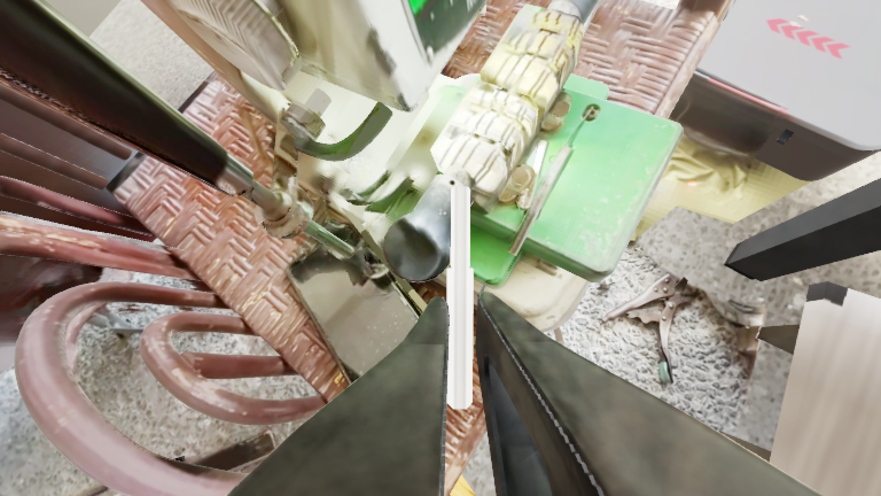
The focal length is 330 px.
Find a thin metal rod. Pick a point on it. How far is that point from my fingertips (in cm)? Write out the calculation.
Where the fingertips would meet: at (460, 312), depth ~ 9.5 cm
Thin metal rod: at (558, 170), depth ~ 19.9 cm
Forward = object depth - fingertip depth = 19.9 - 9.5 = 10.4 cm
Right of the fingertips ~ 6.6 cm
Down from the fingertips ~ -6.6 cm
Straight-line distance = sqrt(forward**2 + right**2 + down**2) = sqrt(10.4**2 + 6.6**2 + (-6.6)**2) = 14.0 cm
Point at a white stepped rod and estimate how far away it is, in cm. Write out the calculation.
Location: (455, 284)
Opposite edges: (460, 187), (460, 408)
Apparent span = 408 - 187 = 221 px
True span ~ 6.6 cm
Distance = focal length * true span / apparent span = 330 * 6.6 / 221 = 9.9 cm
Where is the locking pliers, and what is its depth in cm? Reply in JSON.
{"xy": [677, 293], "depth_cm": 56.6}
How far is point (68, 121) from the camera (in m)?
0.387
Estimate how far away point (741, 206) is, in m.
0.574
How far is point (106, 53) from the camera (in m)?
0.097
